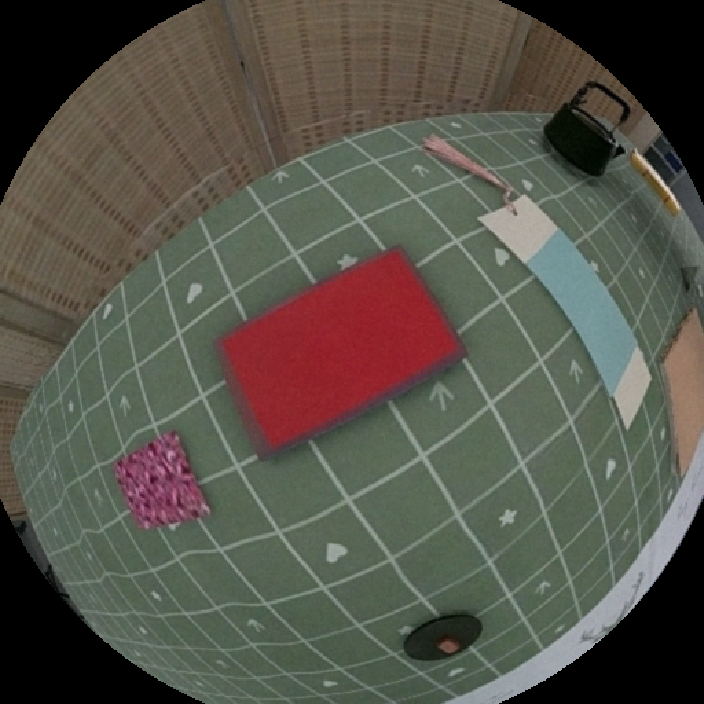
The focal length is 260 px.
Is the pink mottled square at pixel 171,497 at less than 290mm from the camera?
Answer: Yes
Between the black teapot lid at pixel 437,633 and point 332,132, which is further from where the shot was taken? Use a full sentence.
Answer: Comparing point 332,132 with the black teapot lid at pixel 437,633, the object at greater depth is point 332,132.
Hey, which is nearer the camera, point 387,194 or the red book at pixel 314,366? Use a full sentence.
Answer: Checking point 387,194 against the red book at pixel 314,366, the one with less depth is the red book at pixel 314,366.
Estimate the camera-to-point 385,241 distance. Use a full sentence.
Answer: Point 385,241 has a depth from the camera of 157mm.
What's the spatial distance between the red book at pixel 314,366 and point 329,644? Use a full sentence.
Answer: A string stretched from the red book at pixel 314,366 to point 329,644 would measure 206mm.
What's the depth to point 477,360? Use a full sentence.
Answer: Measured from the camera, point 477,360 is 140mm away.
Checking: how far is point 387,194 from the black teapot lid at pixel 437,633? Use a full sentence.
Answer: The straight-line distance between point 387,194 and the black teapot lid at pixel 437,633 is 312mm.
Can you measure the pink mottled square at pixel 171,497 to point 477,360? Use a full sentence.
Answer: The vector from the pink mottled square at pixel 171,497 to point 477,360 has a length of 214mm.
